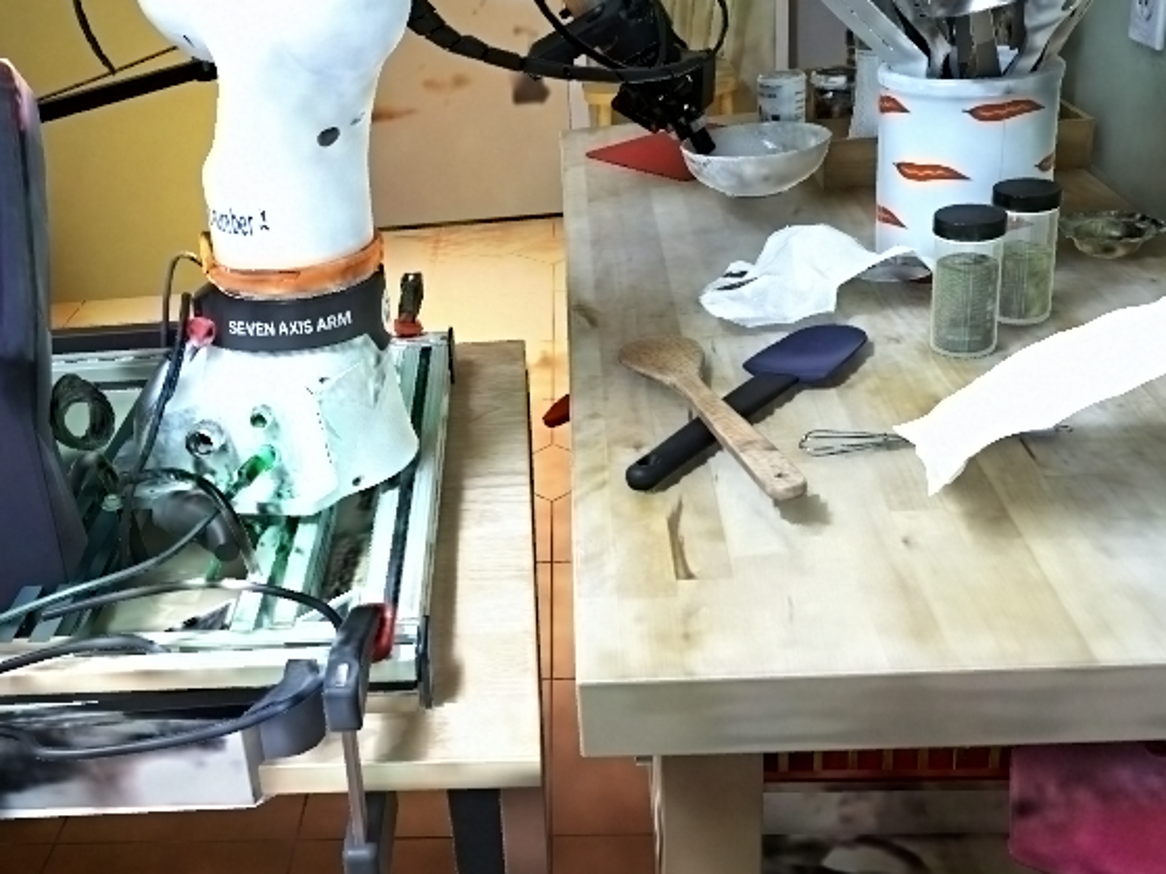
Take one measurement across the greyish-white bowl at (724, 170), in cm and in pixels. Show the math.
Physical size ~ 13.0 cm
Edges: (684, 159), (823, 159)
Size in the image = 823 - 684 = 139 px
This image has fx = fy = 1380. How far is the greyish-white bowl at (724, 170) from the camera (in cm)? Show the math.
Depth = focal length * physical size / size in the image = 1380 * 13.0 / 139 = 129.1 cm
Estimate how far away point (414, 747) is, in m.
0.766
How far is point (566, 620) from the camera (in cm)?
238.2
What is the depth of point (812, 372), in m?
1.004
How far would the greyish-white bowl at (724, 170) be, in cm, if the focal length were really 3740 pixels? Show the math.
Depth = focal length * physical size / size in the image = 3740 * 13.0 / 139 = 349.8 cm
